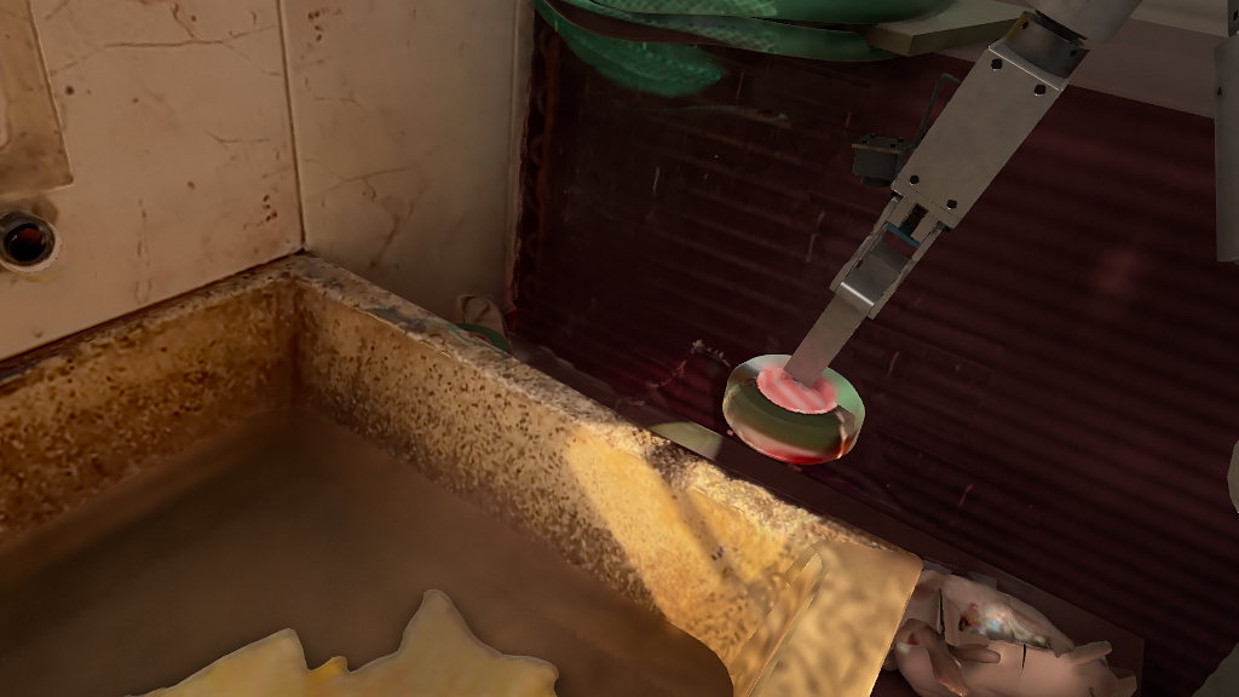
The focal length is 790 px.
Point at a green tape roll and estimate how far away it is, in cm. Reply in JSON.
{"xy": [777, 414], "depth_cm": 48.8}
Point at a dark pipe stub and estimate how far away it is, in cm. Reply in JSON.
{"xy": [40, 251], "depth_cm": 46.4}
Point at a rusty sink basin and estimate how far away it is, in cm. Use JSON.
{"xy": [753, 566], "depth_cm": 47.1}
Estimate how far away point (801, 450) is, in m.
0.48
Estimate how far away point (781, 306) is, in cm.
70.9
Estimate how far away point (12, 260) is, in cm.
44.5
